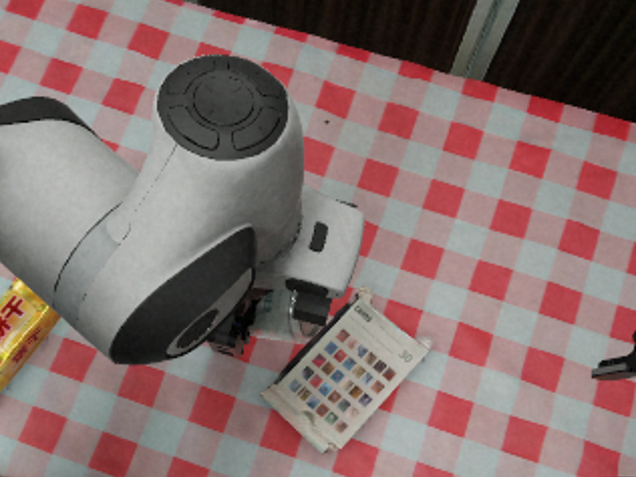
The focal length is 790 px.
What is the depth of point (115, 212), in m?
0.421
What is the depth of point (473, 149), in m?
0.927
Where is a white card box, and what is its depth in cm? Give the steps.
Pixel: (359, 383)
Edges: (294, 428), (390, 321)
Span in pixels = √((390 − 294)² + (428 − 321)²) = 144 px
Physical span ≈ 15.8 cm
Depth = focal length × physical span / span in pixels = 790 × 15.8 / 144 = 86.7 cm
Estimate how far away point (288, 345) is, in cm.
86.2
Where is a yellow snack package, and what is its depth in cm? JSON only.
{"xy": [5, 357], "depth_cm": 81.0}
